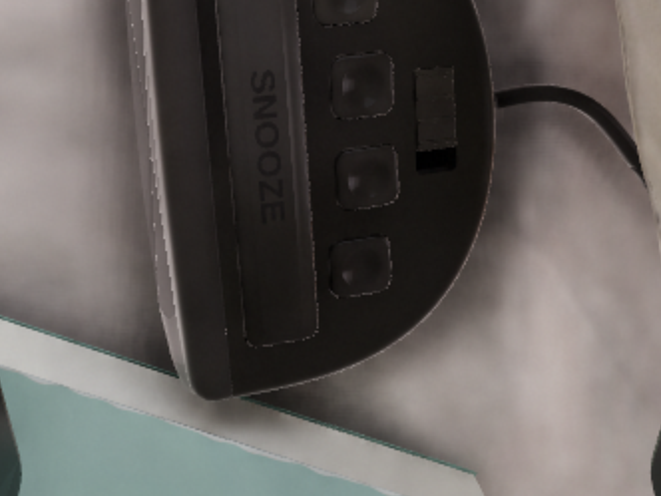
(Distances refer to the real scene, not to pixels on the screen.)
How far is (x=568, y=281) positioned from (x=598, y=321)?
13 mm

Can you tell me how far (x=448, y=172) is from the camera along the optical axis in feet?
0.464

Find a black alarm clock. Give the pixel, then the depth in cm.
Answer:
(375, 38), 13.1 cm

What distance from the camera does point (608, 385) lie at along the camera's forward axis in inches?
7.42

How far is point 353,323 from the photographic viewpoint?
5.69 inches

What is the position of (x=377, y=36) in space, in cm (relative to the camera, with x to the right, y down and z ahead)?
(0.8, -3.5, 13.1)

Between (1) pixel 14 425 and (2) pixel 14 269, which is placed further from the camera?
(2) pixel 14 269

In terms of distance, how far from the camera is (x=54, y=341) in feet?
0.516

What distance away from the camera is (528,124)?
17.2 centimetres

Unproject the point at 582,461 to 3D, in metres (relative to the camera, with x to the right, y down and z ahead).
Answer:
(0.055, 0.046, 0.188)

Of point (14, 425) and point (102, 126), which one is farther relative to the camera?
point (102, 126)

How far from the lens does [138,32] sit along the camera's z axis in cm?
14.0

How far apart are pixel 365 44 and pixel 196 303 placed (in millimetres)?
51

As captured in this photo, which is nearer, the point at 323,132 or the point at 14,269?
the point at 323,132

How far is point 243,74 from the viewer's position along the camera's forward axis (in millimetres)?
124

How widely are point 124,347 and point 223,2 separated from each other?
0.083 metres

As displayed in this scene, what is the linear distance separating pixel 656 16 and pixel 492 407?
94 mm

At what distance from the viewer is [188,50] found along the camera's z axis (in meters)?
0.123
